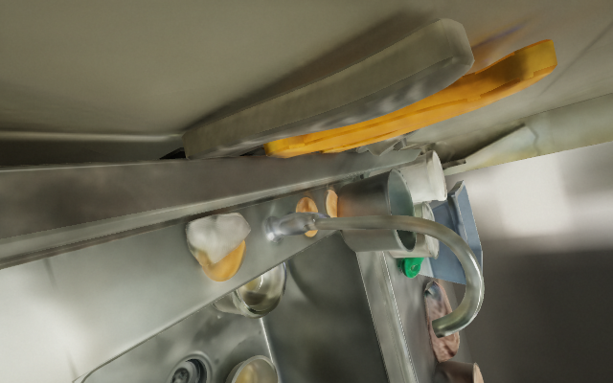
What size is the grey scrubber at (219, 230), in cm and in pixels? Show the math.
True span: about 6.6 cm
Endpoints: (190, 251), (241, 215)
Span in the image = sqrt((241 - 190)^2 + (251 - 215)^2) = 62 px
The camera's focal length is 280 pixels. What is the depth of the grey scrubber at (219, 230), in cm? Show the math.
Distance from the camera = focal length * true span / span in the image = 280 * 6.6 / 62 = 29.8 cm
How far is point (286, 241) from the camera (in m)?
0.444
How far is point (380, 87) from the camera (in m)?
0.084
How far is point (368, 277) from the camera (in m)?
0.655
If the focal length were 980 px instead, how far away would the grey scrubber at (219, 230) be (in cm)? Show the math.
Distance from the camera = focal length * true span / span in the image = 980 * 6.6 / 62 = 104.3 cm
